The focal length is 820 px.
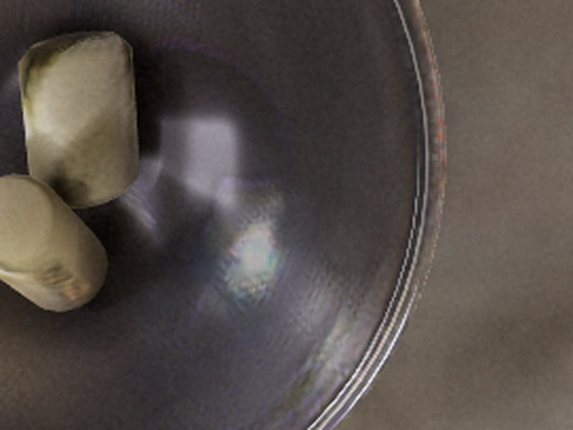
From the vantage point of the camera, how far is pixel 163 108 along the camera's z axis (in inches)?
7.56

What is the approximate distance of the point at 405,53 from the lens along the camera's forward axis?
13.6cm

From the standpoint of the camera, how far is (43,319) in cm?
19.0

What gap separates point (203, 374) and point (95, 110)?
0.201 feet

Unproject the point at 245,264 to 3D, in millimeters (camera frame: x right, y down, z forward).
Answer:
(-9, 11, 182)

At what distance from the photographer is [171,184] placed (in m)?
0.19

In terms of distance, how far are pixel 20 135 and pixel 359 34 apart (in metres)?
0.09

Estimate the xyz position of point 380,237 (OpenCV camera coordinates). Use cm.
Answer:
(1.7, 0.4, 15.3)

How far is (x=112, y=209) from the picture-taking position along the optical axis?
0.20 meters

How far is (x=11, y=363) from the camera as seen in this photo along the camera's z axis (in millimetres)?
182

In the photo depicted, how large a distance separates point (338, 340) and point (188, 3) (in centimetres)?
7.7

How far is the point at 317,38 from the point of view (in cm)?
15.5

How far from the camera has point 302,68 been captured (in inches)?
6.40

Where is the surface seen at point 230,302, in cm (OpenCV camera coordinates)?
(-1.3, 2.0, 18.1)

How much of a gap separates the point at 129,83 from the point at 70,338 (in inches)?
2.41

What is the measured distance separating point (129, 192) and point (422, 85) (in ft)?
0.29

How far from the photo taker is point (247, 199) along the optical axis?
183mm

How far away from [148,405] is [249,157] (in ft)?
0.19
